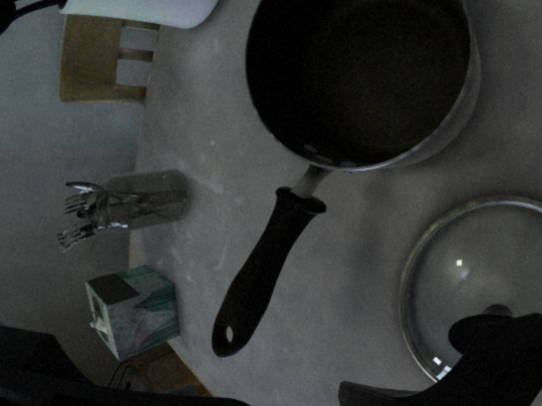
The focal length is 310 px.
Input: For the fingers to point straight at the clear glass cutlery jar at (x=129, y=196), how much horizontal and vertical travel is needed? Report lengths in meters.
Output: Left by 0.165 m, up by 0.039 m
Input: What side-to-side motion aligns the claw with the black pot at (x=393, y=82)? Report lengths in meters.
Output: Right by 0.100 m
Input: Up or down in my own frame, to aim at the black pot?
Output: Up
Input: What movement along the gripper's own three axes takes its tips to pixel (x=255, y=268)? Report lengths in meters.
Output: Left by 0.008 m, up by 0.028 m, forward by 0.084 m
Input: Compute the lateral displacement of the silver fork at (x=86, y=230) from the center of the fingertips. Report lengths in meters.
Output: Left by 0.233 m
Input: How far back from the lens is the silver fork at (x=86, y=230)? Report lengths in meters.
Output: 0.370 m
Input: How far to the left or right of where the gripper is pointing is pixel (x=238, y=313)? Report lengths in meters.
Output: Left by 0.020 m
